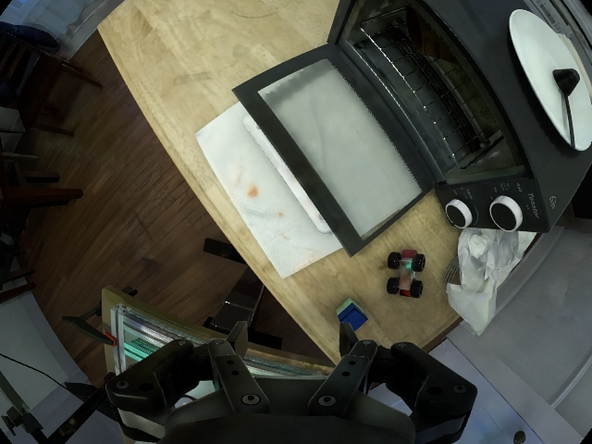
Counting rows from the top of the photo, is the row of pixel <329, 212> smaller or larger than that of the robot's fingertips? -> Smaller
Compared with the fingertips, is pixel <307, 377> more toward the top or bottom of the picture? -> Bottom
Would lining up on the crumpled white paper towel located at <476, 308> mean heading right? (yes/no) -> Yes
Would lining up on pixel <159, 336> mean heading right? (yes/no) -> No
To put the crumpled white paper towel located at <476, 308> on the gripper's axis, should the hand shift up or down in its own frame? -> down
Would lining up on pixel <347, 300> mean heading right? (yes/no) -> Yes
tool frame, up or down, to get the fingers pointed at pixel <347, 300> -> down
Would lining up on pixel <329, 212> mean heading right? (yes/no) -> Yes
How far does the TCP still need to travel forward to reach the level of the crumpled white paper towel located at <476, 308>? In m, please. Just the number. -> 0.173
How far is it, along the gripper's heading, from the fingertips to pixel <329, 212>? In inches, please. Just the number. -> 5.6
